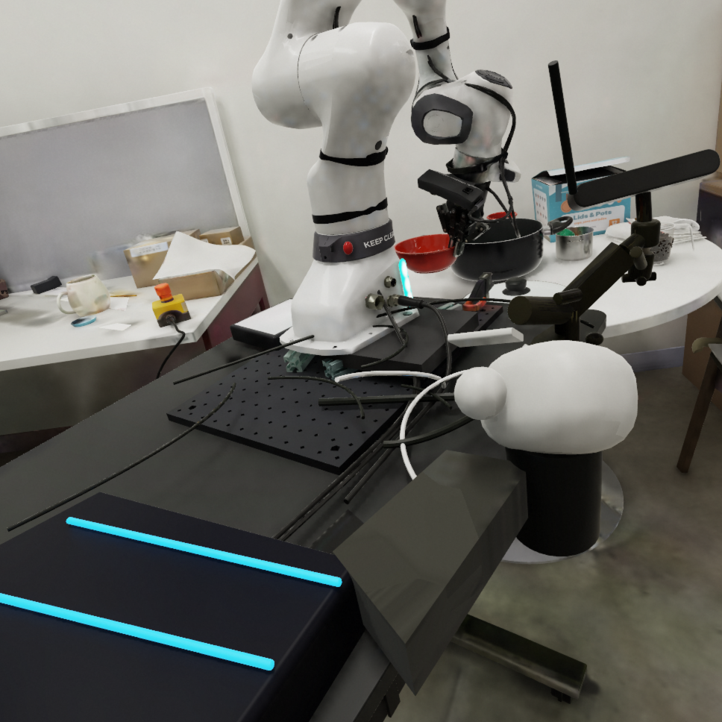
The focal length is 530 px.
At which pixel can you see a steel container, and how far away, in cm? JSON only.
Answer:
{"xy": [576, 249], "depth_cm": 133.1}

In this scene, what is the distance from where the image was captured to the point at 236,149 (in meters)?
1.911

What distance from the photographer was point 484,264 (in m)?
1.275

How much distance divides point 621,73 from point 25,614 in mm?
2109

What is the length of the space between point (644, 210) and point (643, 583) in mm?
1068

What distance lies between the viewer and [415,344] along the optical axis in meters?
0.708

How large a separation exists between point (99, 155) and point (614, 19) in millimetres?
1799

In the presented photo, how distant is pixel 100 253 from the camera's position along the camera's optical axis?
6.720ft

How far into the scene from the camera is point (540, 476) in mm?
432

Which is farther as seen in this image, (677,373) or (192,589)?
(677,373)

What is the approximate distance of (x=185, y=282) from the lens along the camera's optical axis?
1597 millimetres

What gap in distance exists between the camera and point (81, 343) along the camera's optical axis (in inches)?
56.01

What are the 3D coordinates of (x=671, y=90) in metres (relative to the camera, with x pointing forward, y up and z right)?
(1.777, 0.915, 1.052)

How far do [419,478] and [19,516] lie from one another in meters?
0.461

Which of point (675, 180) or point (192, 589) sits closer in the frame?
point (192, 589)

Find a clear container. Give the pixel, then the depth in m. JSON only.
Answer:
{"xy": [667, 233], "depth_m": 1.182}

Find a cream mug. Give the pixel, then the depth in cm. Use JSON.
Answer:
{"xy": [95, 294], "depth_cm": 164.0}

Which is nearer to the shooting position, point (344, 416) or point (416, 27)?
point (344, 416)

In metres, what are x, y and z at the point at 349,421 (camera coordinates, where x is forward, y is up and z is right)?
(0.638, -0.072, -0.014)

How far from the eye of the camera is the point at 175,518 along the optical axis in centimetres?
46.3
